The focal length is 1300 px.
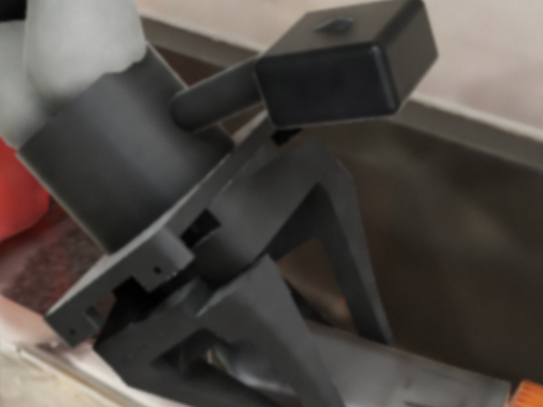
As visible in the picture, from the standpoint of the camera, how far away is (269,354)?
40.4 cm

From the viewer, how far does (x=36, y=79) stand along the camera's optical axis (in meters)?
0.41

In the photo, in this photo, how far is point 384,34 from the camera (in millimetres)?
359

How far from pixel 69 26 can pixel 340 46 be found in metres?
0.09

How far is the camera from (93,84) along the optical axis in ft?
1.32

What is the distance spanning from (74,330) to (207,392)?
49 millimetres

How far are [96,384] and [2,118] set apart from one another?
0.467ft

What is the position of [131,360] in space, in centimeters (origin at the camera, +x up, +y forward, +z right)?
(-5.0, 41.9, -4.4)

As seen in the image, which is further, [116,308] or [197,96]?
[116,308]

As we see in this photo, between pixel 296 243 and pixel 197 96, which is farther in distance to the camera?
pixel 296 243

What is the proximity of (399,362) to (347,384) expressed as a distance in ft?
0.08

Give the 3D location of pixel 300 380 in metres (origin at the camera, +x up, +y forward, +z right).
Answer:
(-0.056, 0.412, 0.009)

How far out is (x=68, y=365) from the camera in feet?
1.75

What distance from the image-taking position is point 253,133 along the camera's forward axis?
427mm

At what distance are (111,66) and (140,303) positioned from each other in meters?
0.08

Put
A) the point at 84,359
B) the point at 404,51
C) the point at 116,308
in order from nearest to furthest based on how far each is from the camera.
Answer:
the point at 404,51
the point at 116,308
the point at 84,359

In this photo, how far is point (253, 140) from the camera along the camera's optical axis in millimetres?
425

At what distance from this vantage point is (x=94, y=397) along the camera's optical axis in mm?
523

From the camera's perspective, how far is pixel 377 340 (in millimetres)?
455

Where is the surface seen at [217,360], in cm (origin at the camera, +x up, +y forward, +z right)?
(-5.4, 44.7, -1.8)

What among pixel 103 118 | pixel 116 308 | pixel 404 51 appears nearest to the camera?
pixel 404 51

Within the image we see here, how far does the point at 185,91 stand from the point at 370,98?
0.07 meters

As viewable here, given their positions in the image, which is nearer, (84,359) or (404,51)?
(404,51)
